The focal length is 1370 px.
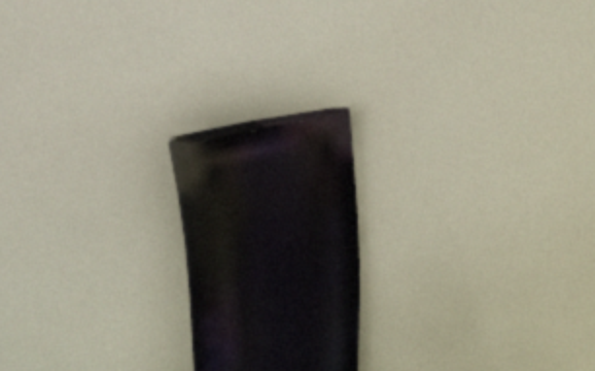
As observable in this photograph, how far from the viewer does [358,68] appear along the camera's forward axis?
11.5cm

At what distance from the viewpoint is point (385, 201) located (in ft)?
0.407

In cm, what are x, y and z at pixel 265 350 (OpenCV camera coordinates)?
(-0.3, 1.6, 13.3)

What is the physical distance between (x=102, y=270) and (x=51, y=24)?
2.7 centimetres

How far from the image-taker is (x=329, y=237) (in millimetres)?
126

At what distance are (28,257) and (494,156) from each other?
1.76 inches

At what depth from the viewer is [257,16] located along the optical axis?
112mm

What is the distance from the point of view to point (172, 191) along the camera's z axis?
124 millimetres

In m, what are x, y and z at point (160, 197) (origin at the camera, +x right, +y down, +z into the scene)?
(-0.012, 0.001, 0.125)

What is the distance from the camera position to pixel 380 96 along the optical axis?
0.117 meters

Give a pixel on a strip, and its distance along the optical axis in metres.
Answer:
[302,278], 0.128 metres

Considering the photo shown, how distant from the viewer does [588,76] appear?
0.377 ft

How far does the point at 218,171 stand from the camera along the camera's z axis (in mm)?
118

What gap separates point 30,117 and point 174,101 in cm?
1.3
